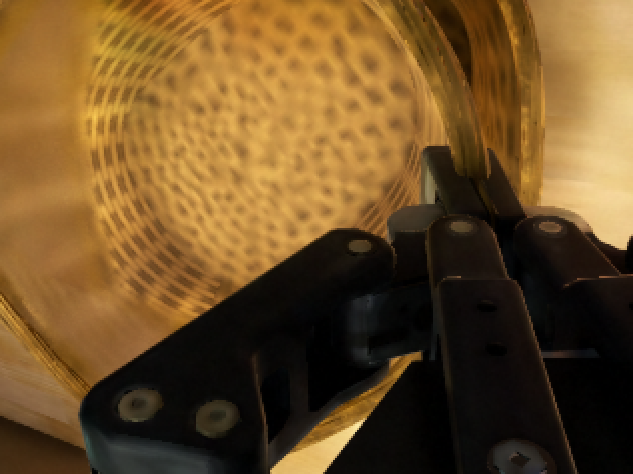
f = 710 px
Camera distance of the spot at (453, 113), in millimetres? Roughly 143 millimetres from the viewpoint.
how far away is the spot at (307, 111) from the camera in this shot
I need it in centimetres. About 23.4 centimetres from the camera.
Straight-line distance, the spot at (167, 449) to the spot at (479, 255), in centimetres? approx 6.0 centimetres
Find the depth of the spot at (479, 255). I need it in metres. Maybe 0.117 metres.
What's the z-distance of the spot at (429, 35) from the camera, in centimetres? About 13.8 centimetres.
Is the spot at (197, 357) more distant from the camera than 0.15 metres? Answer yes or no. no
